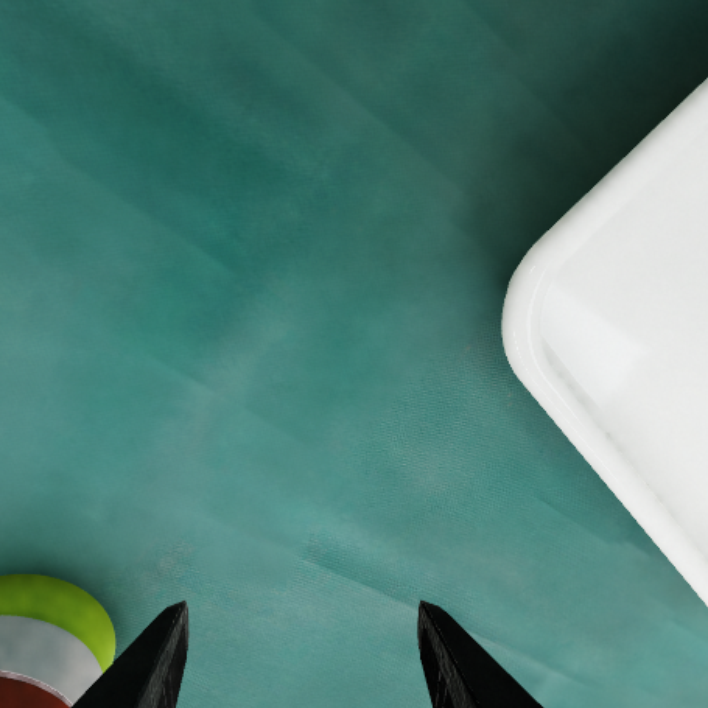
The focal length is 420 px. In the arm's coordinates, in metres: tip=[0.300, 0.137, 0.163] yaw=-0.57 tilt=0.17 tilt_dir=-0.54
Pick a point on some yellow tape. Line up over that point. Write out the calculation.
Yellow tape: pixel (10, 590)
Going straight down, the gripper lands at: (257, 408)
Gap right in the image: about -0.096 m
Gap up in the image: about -0.064 m
Image right, in the arm's axes = (cos(yaw), sin(yaw)) = (cos(-0.57), sin(-0.57)) = (0.842, -0.540)
Image up, in the arm's axes = (-sin(yaw), cos(yaw)) = (0.540, 0.842)
Move = gap right * image right + gap up * image up = -0.096 * (0.842, -0.540) + (-0.064) * (0.540, 0.842) = (-0.115, -0.002) m
New position = tip + move = (0.300, 0.137) + (-0.115, -0.002) = (0.185, 0.135) m
Distance to move = sqrt((-0.115)^2 + (-0.002)^2) = 0.115 m
Lined up already (within 0.02 m)? 0.115 >= 0.02, so no
